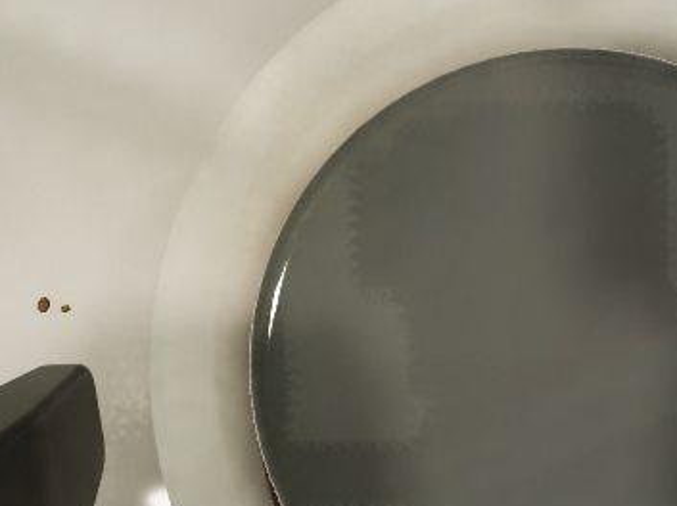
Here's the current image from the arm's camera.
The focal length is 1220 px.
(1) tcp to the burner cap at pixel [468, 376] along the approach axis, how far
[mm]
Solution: 13 mm in the pointing direction.
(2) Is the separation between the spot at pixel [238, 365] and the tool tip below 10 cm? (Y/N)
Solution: Y.
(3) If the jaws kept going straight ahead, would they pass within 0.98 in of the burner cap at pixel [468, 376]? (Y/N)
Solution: Y.
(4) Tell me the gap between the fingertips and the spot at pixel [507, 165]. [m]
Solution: 0.027 m in a straight line.
